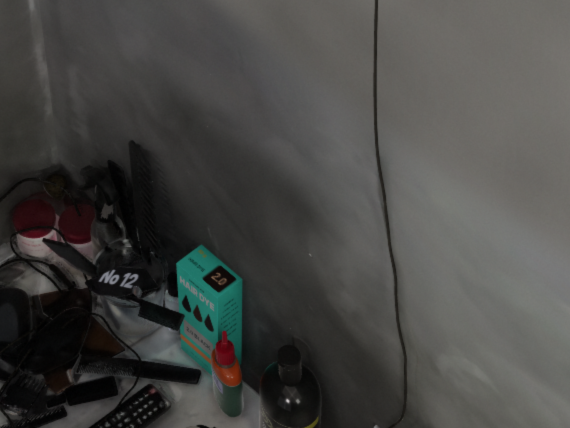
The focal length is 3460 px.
<question>Distance of point [47, 332] relative to point [69, 407], in feet? Format: JSON</question>
<answer>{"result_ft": 0.4}</answer>
<question>what is distance of the short black comb at [77, 393] to the camera
In feet, please. Format: JSON</question>
<answer>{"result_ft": 14.5}</answer>
<question>What's the distance to the black guard comb at [20, 403] from the camera position, in feet? Format: JSON</question>
<answer>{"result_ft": 14.5}</answer>
